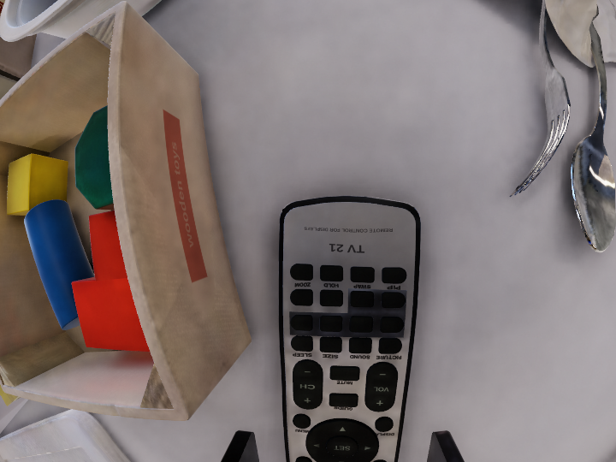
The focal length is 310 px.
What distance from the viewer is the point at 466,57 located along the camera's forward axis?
0.116 meters

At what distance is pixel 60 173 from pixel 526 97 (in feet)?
0.819

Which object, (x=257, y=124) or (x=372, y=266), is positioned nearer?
(x=372, y=266)

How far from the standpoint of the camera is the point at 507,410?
4.58 inches

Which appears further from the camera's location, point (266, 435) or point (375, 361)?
point (266, 435)

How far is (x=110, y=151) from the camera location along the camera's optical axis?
69 mm

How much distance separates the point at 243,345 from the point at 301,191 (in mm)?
69

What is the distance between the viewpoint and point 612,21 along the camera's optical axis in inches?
3.71

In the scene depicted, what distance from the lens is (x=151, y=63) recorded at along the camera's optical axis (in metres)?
0.087

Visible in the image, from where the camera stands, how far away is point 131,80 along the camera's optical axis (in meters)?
0.076

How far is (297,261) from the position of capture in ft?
0.343

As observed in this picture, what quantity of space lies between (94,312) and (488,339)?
17.4 centimetres

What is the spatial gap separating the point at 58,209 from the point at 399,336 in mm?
169

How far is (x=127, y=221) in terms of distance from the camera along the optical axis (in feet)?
0.227

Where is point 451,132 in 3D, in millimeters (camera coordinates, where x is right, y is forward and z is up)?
(62, 118, 43)

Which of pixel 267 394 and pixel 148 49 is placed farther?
pixel 267 394

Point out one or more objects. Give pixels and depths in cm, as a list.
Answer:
- black silver remote (329, 315): 10.4 cm
- silverware spoon (601, 194): 10.3 cm
- silverware fork (557, 108): 9.9 cm
- yellow block (34, 186): 11.5 cm

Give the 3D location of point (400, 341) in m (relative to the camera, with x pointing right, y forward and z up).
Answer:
(0.032, 0.100, -0.039)
